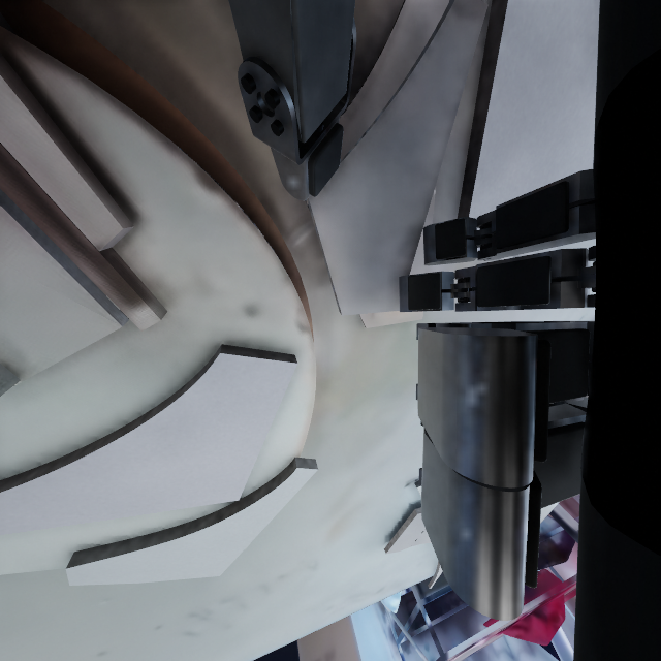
lens-to-flat grey offcut at (376,175) distance: 12.6 cm
dist the long strip at (116,284) to the flat grey offcut at (376,175): 13.4 cm
the long strip at (116,284) distance to camera: 10.1 cm
nearest pick (the spot at (348,128), the spot at (286,61)): The spot at (286,61)
depth of the spot at (221,435): 15.7 cm
